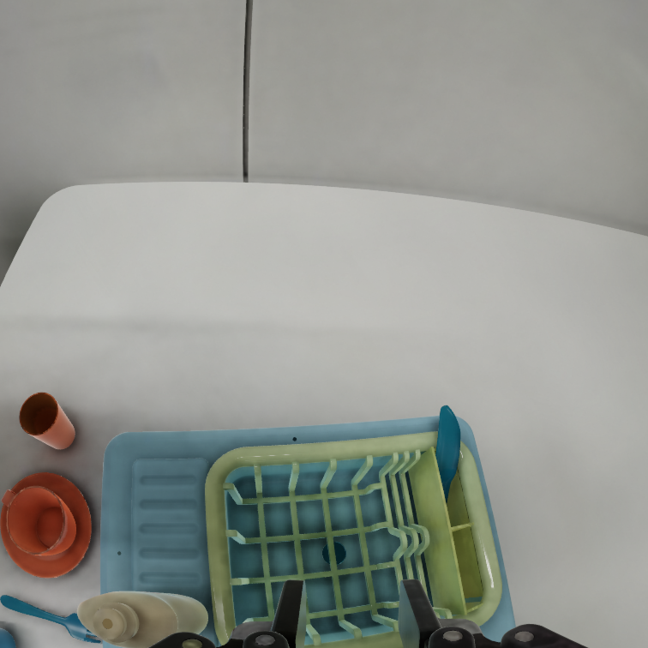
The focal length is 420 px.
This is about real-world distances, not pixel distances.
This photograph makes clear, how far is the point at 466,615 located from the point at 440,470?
104 mm

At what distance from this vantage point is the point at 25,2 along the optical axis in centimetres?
30.9

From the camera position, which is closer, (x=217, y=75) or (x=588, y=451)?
(x=588, y=451)

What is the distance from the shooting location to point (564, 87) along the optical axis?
45.4 centimetres

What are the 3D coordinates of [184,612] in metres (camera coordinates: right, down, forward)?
(-0.068, 0.140, 0.164)

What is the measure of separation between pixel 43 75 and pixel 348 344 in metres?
0.52

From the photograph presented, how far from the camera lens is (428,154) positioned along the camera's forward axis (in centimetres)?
56.2

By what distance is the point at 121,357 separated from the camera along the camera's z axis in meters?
0.40

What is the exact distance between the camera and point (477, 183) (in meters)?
0.60

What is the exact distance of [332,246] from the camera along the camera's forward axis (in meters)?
0.53

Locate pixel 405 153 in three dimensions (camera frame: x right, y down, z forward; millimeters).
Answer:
(116, -242, 561)

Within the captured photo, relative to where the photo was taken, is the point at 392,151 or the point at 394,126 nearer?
the point at 394,126

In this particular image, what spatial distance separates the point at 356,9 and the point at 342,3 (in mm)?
17

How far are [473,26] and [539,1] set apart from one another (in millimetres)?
95

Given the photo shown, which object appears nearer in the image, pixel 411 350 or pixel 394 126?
pixel 411 350

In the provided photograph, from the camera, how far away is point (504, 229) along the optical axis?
1.983 ft

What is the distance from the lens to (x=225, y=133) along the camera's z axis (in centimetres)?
51.8
